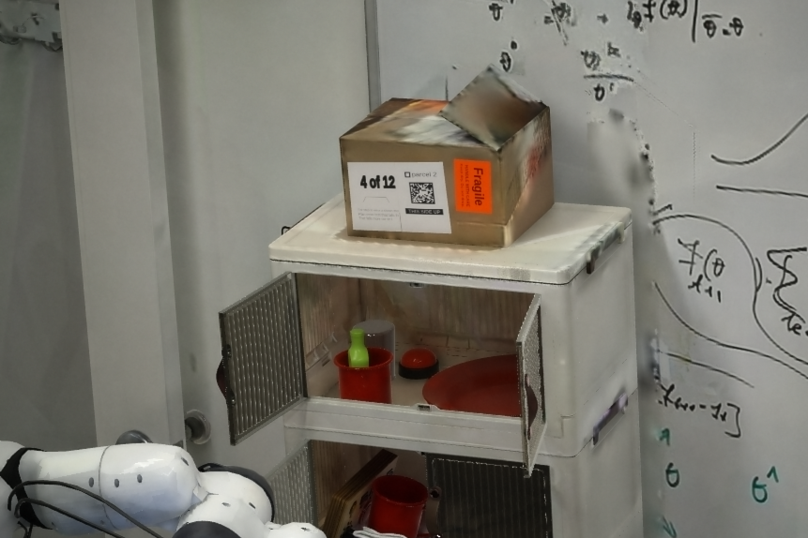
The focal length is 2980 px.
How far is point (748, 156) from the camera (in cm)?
435.7
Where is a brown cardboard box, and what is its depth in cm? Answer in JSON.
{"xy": [419, 156], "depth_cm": 431.4}
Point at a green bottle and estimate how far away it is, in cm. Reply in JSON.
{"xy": [358, 361], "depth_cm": 446.6}
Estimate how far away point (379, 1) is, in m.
4.685
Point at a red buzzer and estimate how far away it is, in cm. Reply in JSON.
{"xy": [428, 365], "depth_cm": 461.5}
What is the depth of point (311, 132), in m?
4.868
